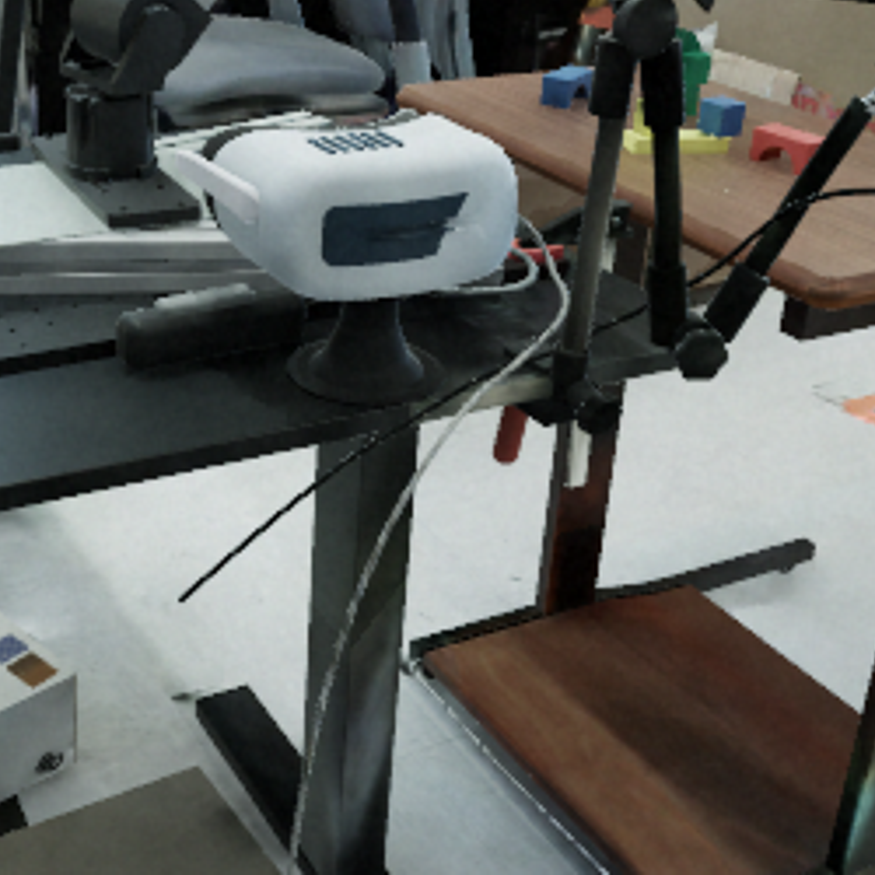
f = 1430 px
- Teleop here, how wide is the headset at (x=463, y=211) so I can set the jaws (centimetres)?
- 10.4 cm
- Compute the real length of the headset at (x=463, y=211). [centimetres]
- 18.2 cm
